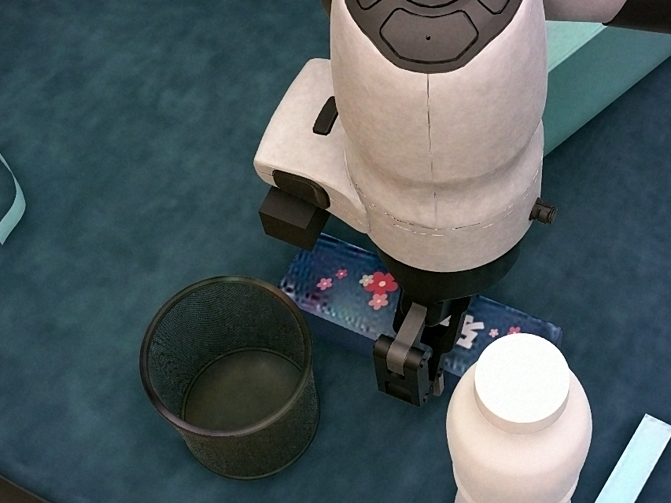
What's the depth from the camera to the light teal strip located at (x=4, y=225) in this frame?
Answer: about 932 millimeters
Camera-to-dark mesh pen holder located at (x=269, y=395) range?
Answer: about 879 millimeters
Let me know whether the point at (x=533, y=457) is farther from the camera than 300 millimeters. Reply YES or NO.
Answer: YES
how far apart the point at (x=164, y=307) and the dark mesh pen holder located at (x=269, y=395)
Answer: about 108 millimeters
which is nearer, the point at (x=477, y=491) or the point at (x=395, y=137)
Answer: the point at (x=395, y=137)
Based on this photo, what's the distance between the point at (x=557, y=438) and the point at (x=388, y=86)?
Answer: about 178 millimeters
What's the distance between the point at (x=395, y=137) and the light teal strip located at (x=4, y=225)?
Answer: about 414 millimeters
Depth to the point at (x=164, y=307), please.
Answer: about 803 millimeters
